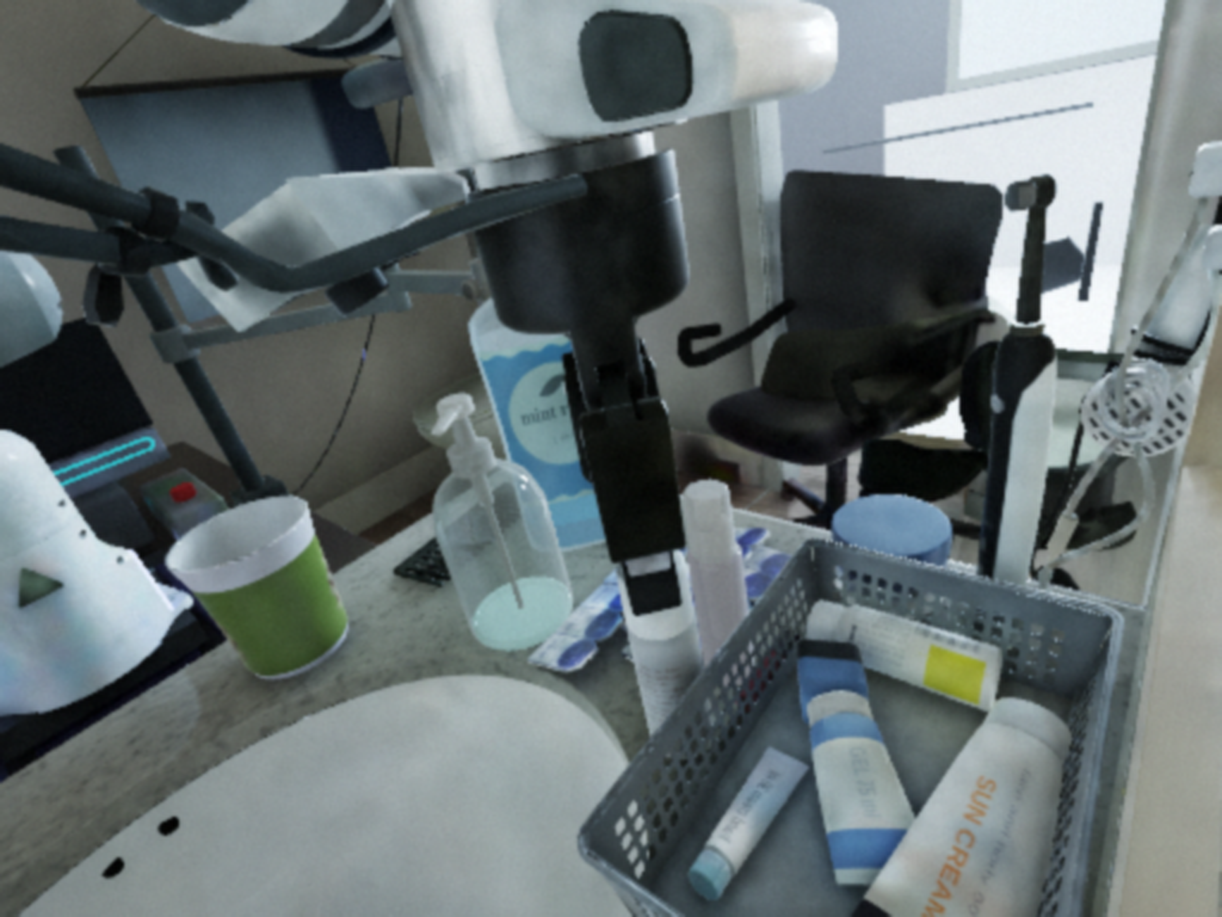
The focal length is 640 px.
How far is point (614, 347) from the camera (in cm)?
21.4
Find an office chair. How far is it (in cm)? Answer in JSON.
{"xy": [848, 237], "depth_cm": 169.6}
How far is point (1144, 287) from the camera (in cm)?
128.2
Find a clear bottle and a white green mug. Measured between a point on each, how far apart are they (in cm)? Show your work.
Clear bottle: pixel (523, 567), depth ~ 40.9 cm
White green mug: pixel (280, 569), depth ~ 42.5 cm
Gap in the image plane ~ 16.4 cm
Depth gap = 42.5 - 40.9 = 1.6 cm
Distance = sqrt(gap in the image plane**2 + depth gap**2) = sqrt(16.4**2 + 1.6**2) = 16.5 cm
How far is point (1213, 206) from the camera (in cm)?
116.7
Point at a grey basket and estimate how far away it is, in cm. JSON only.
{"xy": [798, 879], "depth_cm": 27.5}
